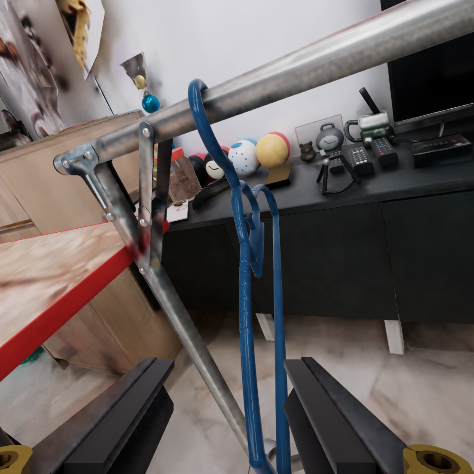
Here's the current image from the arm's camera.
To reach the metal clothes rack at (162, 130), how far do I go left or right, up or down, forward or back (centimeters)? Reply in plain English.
The move that takes the tool tip to the metal clothes rack at (162, 130), in its own frame, is 5.3 cm left, 15.0 cm up and 8.6 cm forward.

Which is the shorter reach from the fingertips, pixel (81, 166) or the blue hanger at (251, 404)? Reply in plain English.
The jaws are nearer to one of pixel (81, 166) and the blue hanger, namely the blue hanger.

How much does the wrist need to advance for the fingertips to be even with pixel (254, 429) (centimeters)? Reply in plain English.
The gripper's remaining advance to be level with pixel (254, 429) is 1.1 cm.

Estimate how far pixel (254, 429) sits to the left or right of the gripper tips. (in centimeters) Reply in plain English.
Lining my fingers up with pixel (254, 429) takes a sideways move of 1.1 cm right.

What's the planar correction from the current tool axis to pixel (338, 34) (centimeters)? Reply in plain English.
Aiming the tool tip at pixel (338, 34) without moving forward requires 5.3 cm right and 16.2 cm up.

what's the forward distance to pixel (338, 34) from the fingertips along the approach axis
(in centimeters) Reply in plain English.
The gripper's remaining advance to be level with pixel (338, 34) is 0.7 cm.

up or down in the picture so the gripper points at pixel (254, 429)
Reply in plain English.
To line up on pixel (254, 429), the camera view shows the gripper should go down.

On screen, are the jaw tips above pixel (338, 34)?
No.

